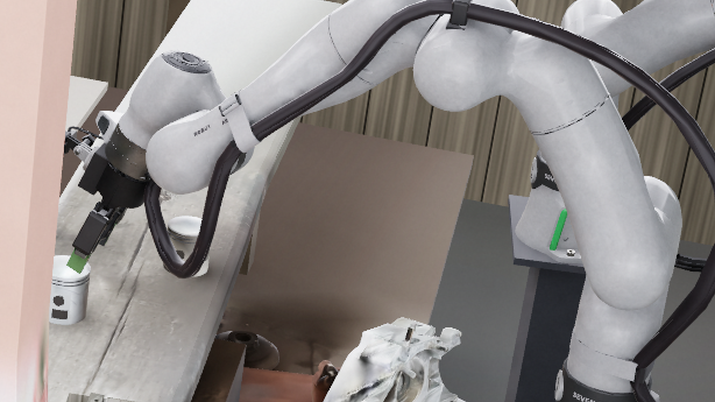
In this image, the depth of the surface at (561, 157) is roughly 2.80 m.
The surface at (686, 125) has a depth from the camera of 2.72 m.
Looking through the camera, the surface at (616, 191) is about 2.78 m away.
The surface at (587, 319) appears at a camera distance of 2.90 m.
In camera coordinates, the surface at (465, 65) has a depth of 2.72 m.
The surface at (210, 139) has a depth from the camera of 2.87 m.
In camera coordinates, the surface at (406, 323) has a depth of 3.40 m.
